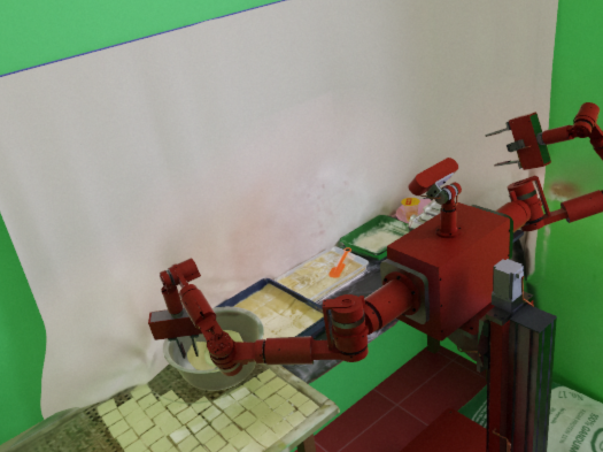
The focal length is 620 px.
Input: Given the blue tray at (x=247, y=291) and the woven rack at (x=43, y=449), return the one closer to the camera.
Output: Going with the woven rack.
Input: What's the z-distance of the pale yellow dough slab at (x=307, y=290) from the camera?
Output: It's roughly 7.1 feet from the lens.
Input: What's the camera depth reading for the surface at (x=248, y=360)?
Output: Roughly 5.0 feet from the viewpoint.
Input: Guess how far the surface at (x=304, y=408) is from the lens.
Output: About 5.5 feet.
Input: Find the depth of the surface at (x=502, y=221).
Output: 5.4 feet from the camera.
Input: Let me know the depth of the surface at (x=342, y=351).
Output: I'd estimate 4.8 feet.
